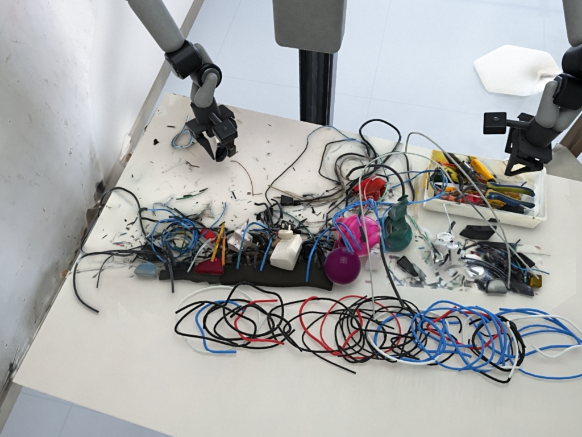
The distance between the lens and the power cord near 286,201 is 122.7 centimetres.
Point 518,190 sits 118.5 centimetres from the camera.
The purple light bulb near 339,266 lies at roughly 106.9 centimetres from the camera.
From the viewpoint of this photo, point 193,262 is 112.5 centimetres away.
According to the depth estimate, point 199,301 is 108.6 centimetres from the camera.
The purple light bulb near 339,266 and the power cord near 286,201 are 24.0 centimetres apart.
